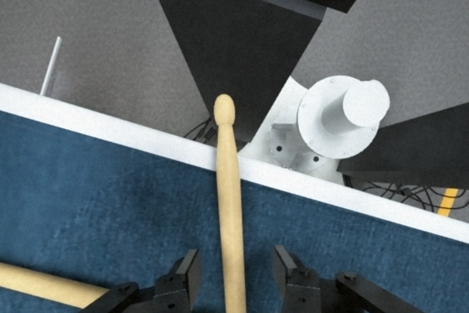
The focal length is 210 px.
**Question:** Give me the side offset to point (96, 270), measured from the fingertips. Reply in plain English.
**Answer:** It comes to 0.110 metres left.

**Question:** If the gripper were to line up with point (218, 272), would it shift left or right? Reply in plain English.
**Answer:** That's left.

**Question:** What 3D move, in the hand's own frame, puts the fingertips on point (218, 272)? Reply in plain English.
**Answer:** It's 0.014 metres left, 0.017 metres down and 0.022 metres forward.

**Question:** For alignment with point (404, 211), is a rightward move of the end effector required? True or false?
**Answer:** True

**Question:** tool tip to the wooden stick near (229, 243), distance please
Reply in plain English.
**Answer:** It measures 0.014 metres.

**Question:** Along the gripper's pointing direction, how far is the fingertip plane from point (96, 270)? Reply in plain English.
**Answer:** I'd say 0.023 metres.

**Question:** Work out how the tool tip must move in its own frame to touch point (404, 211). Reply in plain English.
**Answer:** The TCP reaches point (404, 211) after a tool-frame translation of 0.132 metres right, 0.030 metres up and 0.027 metres forward.

